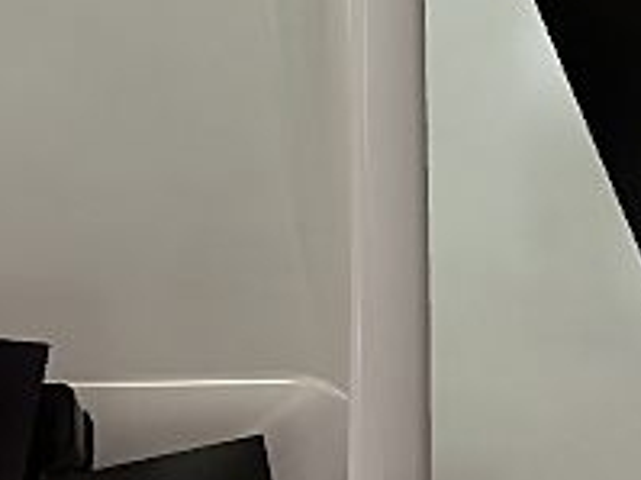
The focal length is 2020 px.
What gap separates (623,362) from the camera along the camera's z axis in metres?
0.39

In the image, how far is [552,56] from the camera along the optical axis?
0.42m

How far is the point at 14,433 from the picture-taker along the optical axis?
34.4 centimetres

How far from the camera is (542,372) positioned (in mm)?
388
